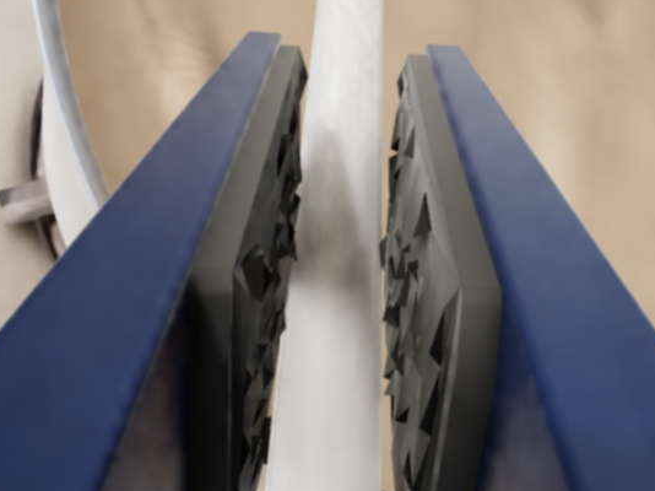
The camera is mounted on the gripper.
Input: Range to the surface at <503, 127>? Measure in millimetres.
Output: 60
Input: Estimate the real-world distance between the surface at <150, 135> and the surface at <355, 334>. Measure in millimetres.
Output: 106
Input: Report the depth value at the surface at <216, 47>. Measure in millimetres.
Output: 195
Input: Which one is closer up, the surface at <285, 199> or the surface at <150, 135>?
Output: surface at <285, 199>
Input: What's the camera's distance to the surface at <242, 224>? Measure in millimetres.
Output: 44
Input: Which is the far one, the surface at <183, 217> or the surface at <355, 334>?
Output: surface at <355, 334>
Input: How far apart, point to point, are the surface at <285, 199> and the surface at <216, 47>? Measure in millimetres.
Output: 139
